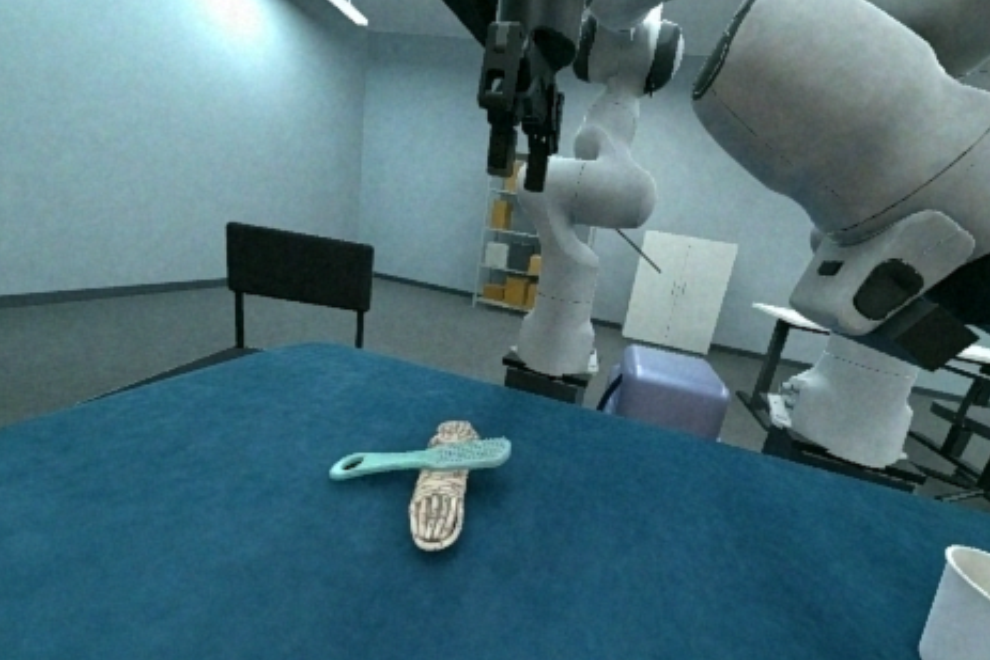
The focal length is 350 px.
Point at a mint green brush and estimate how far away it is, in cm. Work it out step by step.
Pixel: (475, 456)
Opposite edges: (333, 467), (510, 451)
Span in the image = sqrt((510 - 333)^2 + (467 - 451)^2) = 178 px
True span ≈ 17.2 cm
Distance from the camera = focal length * true span / span in the image = 350 * 17.2 / 178 = 33.8 cm
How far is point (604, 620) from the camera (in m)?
0.25
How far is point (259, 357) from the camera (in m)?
0.54
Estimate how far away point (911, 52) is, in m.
0.16
